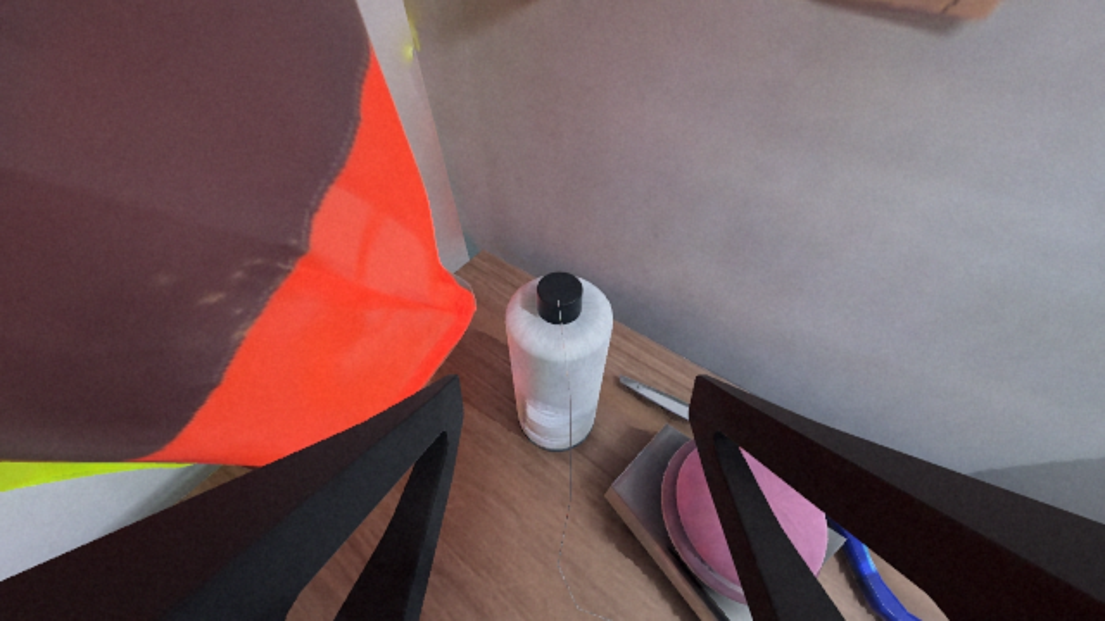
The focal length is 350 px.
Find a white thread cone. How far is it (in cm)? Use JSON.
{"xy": [553, 397], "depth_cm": 15.9}
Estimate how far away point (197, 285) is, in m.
0.088
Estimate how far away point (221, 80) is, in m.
0.075
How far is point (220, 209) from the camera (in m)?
0.084
